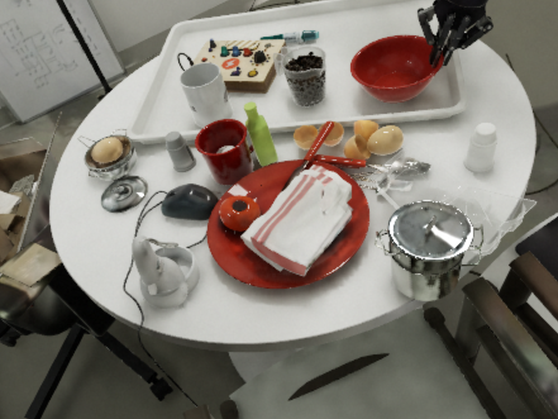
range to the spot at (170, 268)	72.2 cm
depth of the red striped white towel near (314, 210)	71.3 cm
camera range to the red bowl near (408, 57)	97.7 cm
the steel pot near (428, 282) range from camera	63.1 cm
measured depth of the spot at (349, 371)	95.7 cm
